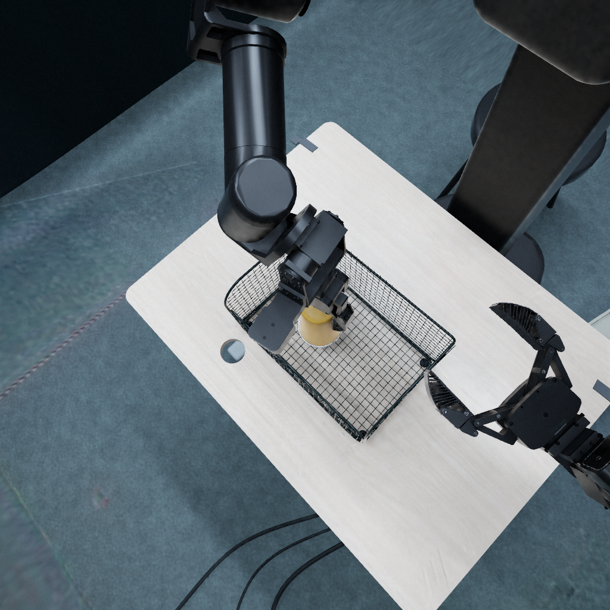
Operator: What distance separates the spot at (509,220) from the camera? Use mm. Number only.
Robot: 915
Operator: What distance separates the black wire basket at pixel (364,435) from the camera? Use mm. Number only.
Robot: 853
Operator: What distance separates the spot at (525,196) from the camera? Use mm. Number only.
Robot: 834
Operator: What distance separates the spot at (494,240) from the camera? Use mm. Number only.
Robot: 996
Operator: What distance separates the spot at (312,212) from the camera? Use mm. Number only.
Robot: 563
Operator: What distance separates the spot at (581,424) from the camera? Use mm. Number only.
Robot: 527
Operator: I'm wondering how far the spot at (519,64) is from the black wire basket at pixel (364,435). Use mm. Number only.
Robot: 627
